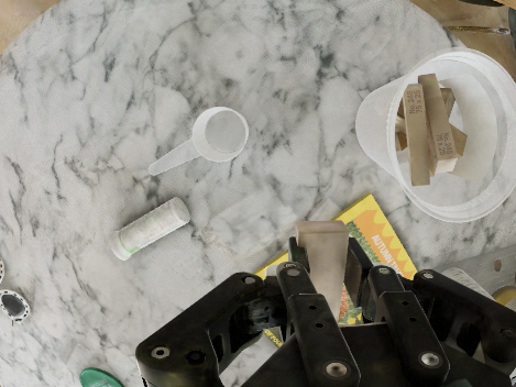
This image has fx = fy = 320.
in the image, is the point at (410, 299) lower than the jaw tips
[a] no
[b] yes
[b]
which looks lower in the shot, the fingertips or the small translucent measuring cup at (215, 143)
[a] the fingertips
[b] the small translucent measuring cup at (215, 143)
[a]
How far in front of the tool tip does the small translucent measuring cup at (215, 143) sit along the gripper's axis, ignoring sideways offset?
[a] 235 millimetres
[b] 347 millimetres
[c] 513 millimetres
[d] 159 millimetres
[d]
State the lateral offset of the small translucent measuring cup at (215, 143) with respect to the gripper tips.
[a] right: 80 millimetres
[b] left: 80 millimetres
[b]
